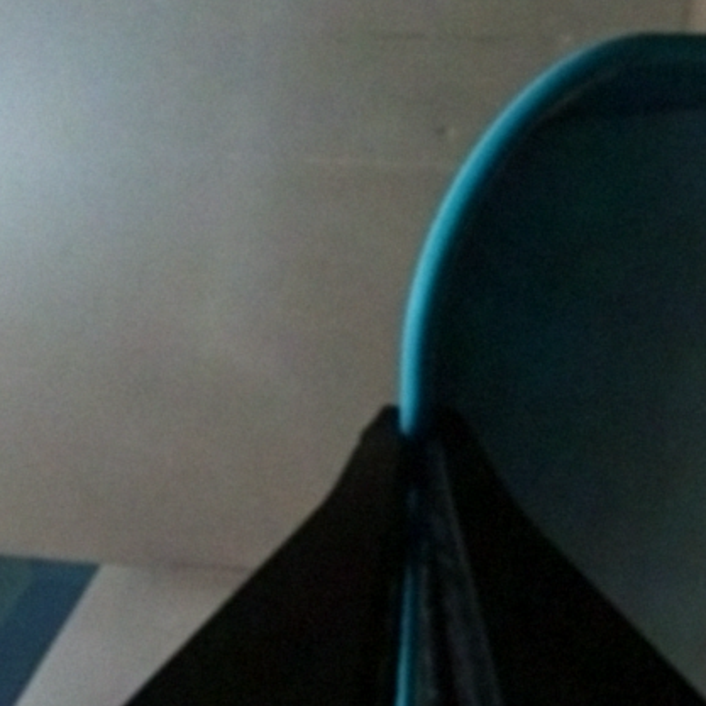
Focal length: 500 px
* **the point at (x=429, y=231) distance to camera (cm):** 54.2
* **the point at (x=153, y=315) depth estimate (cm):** 66.4
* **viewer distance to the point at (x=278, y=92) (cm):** 46.5
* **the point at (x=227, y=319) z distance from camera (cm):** 65.2
